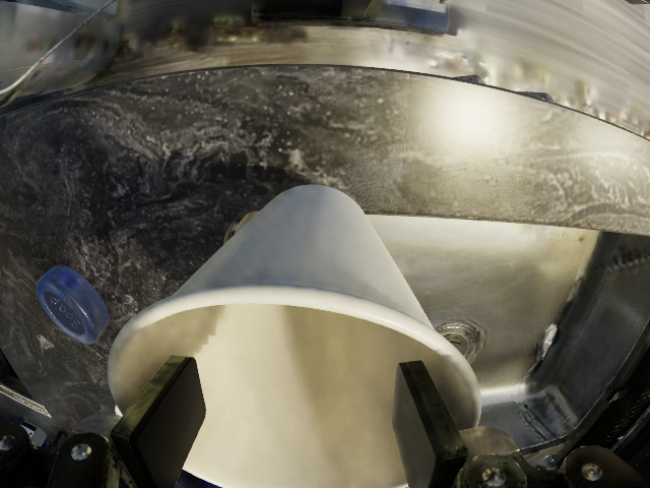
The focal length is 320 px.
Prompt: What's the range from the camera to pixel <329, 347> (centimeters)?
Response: 13.6 cm

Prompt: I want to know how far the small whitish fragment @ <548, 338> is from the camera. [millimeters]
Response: 430 mm

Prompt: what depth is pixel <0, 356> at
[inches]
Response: 14.5 in

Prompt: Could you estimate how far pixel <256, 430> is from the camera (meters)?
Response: 0.099 m

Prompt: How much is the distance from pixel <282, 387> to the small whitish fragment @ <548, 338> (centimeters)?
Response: 51.3 cm

